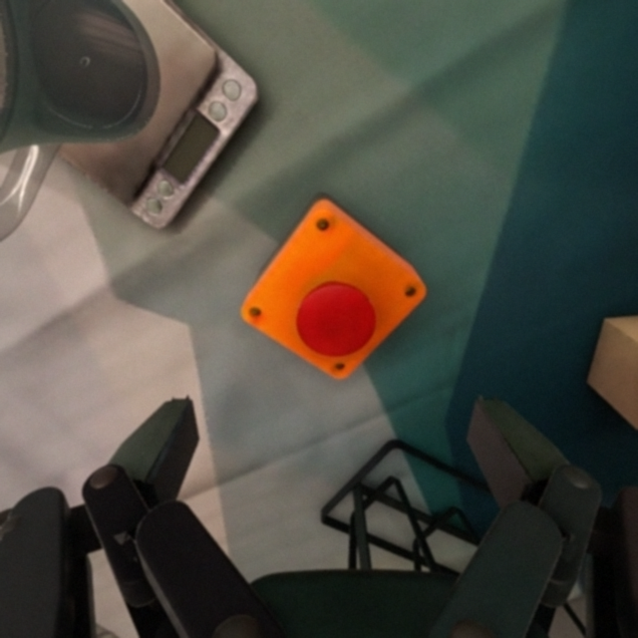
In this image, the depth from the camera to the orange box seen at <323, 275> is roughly 20.3cm.
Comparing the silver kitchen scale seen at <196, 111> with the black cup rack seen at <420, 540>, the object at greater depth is the black cup rack.
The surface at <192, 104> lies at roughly 20.8cm from the camera.
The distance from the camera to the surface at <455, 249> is 26.2cm.
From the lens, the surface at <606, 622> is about 8.2cm away.
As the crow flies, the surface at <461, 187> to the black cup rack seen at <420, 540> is 24.7cm.
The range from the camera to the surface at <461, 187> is 24.4cm.
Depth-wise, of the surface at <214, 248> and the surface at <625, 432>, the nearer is the surface at <214, 248>.
